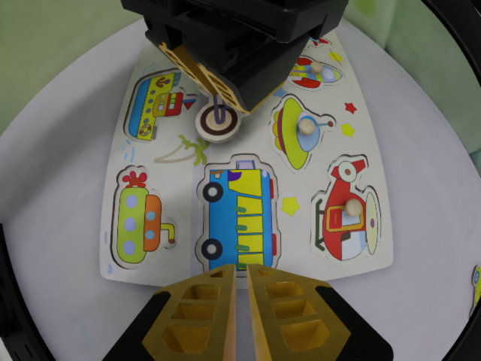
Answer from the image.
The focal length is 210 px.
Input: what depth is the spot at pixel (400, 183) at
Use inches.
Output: 5.8
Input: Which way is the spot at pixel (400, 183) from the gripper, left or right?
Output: right
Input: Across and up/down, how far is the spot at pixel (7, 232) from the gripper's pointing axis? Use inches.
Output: left 10.4, then down 1.2
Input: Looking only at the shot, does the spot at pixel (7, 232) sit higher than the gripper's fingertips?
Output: yes
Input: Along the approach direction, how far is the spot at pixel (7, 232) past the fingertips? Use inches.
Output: 1.5
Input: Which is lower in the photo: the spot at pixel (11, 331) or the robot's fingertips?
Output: the spot at pixel (11, 331)
